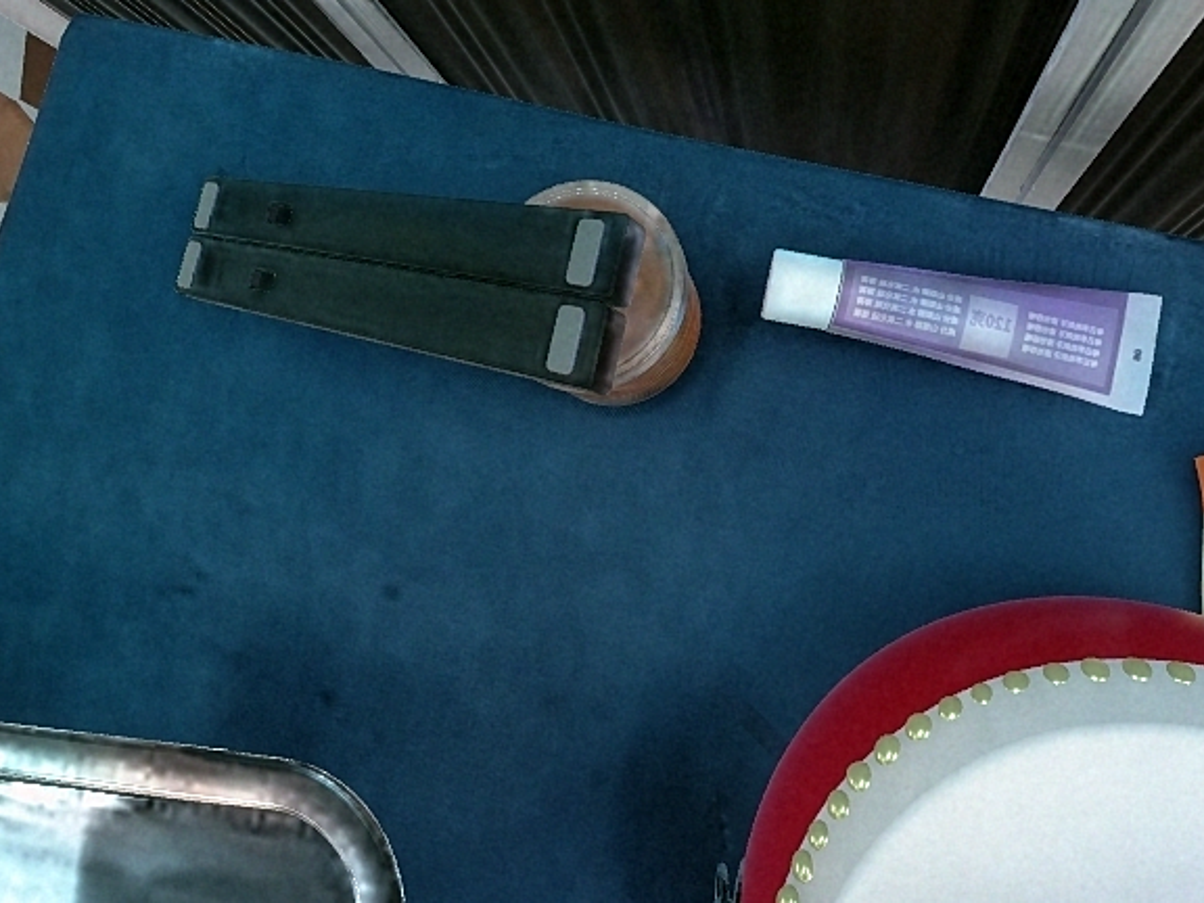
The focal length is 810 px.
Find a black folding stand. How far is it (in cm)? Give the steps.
Location: (496, 253)
Edge pixels: (391, 346), (427, 194)
Apparent size = √((427 − 391)² + (346 − 194)²) = 156 px
Physical size ≈ 6.3 cm
Depth = focal length × physical size / apparent size = 810 × 6.3 / 156 = 32.7 cm
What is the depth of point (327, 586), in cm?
39.8
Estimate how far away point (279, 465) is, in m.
0.41
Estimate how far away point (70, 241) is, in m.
0.45
